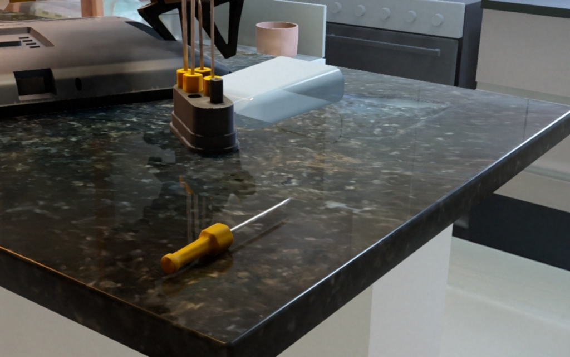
Looking at this photo, is the yellow handled screwdriver at (220, 232) farther from the camera than the white plastic case at (277, 86)?
Nope.
Compute the depth of the black peg at (214, 87) in camera coordinates.
It's about 27.2 inches away.
How far does point (52, 289) lie from the point of view of this shot?
Somewhere near 19.1 inches.
Distance of the screwdriver holder at (218, 138) from the lens?
It's roughly 27.2 inches from the lens.
Measure the straight-line distance from the yellow handled screwdriver at (220, 232) to the screwdriver holder at (218, 138).
Just about 7.8 inches.
